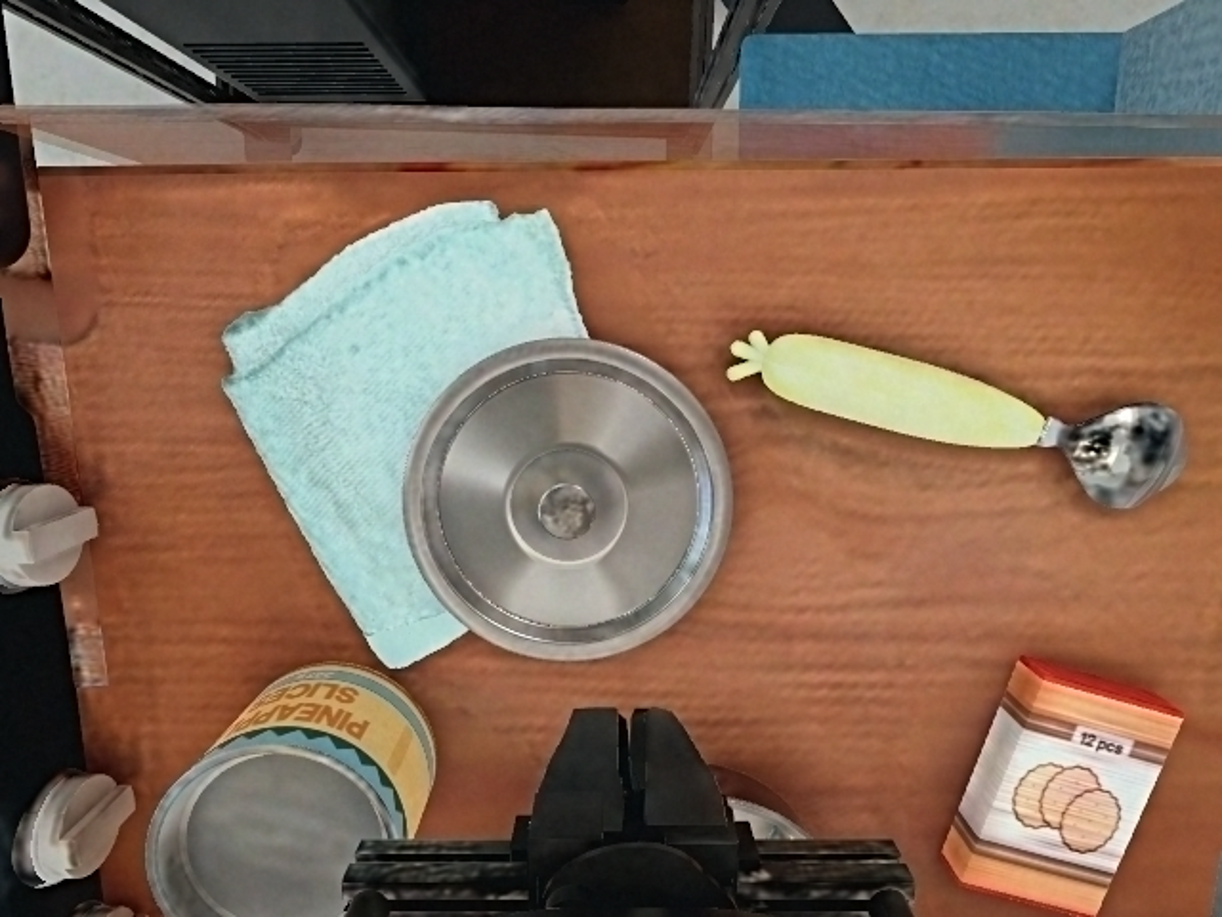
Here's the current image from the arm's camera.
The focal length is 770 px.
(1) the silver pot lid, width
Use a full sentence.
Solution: In reality, the silver pot lid is 10.0 centimeters wide.
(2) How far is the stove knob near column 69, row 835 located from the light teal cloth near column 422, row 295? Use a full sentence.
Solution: The actual distance between the stove knob near column 69, row 835 and the light teal cloth near column 422, row 295 is close to 19.3 centimeters.
